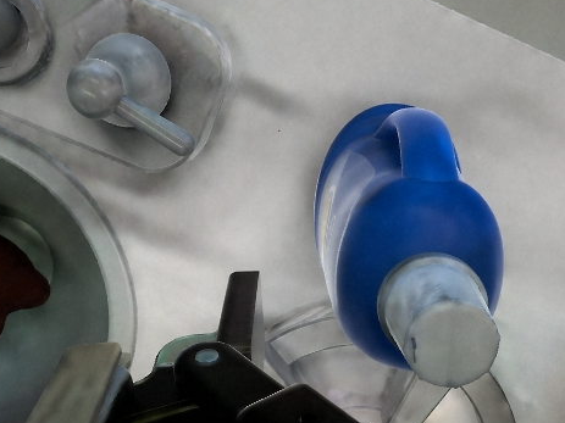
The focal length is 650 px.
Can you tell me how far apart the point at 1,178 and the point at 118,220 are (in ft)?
0.280

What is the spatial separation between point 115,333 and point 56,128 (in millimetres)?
87

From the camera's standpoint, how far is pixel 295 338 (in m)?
0.253

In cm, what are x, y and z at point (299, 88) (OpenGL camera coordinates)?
(0.6, 4.6, -24.3)

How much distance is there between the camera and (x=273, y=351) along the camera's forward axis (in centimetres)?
25.2

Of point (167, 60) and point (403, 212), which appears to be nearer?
point (403, 212)

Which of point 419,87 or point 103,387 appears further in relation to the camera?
point 419,87

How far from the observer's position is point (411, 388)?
0.242m

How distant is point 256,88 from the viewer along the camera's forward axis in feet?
0.800

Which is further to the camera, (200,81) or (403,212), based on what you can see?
(200,81)

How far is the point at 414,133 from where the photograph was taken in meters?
0.168

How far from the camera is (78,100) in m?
0.180

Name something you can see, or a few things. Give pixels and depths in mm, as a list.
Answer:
- tap knob (112, 94): 181 mm
- blue bottle (413, 183): 157 mm

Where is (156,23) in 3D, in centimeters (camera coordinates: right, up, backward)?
(-4.3, 6.4, -22.3)

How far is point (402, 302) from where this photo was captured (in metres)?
0.139

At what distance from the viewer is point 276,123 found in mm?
247

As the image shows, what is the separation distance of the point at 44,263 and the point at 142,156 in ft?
0.413
